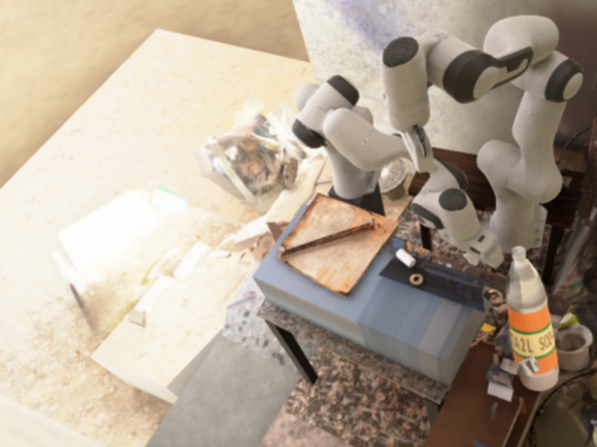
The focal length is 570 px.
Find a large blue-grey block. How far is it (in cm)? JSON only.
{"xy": [300, 301], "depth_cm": 173.6}
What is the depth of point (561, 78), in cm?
131.3
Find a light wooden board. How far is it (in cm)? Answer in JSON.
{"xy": [330, 236], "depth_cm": 177.0}
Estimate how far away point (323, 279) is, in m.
1.711
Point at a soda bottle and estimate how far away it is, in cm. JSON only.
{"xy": [522, 286], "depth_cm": 147.4}
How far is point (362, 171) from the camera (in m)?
2.088
